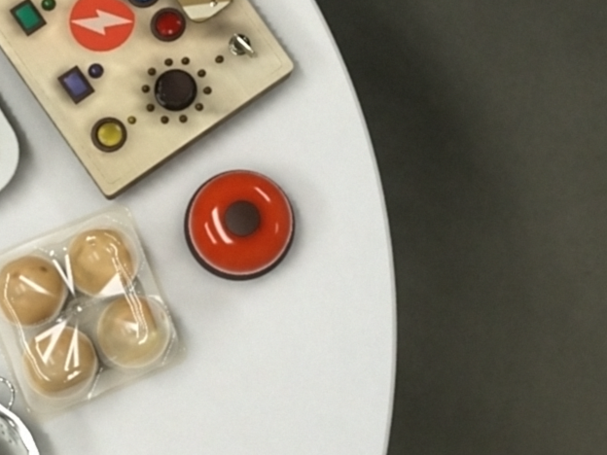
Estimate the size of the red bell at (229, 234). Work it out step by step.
Actual span: about 7.3 cm
Edge pixels: (199, 265), (279, 185)
Span in the image = sqrt((279 - 199)^2 + (265 - 185)^2) = 113 px
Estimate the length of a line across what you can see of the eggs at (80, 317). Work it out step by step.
Actual span: about 10.8 cm
Edge pixels: (45, 231), (111, 394)
Span in the image = sqrt((111 - 45)^2 + (394 - 231)^2) = 176 px
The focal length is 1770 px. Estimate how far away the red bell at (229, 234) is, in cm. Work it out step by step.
Distance from the camera = focal length * actual span / span in the image = 1770 * 7.3 / 113 = 114.3 cm
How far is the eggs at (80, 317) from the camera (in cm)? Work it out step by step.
Distance from the camera = focal length * actual span / span in the image = 1770 * 10.8 / 176 = 108.6 cm
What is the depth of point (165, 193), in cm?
114.5
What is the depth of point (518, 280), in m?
1.89
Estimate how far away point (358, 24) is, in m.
1.93
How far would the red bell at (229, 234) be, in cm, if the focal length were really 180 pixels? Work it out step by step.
Distance from the camera = focal length * actual span / span in the image = 180 * 7.3 / 113 = 11.6 cm
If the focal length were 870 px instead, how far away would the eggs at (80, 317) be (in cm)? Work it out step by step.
Distance from the camera = focal length * actual span / span in the image = 870 * 10.8 / 176 = 53.4 cm
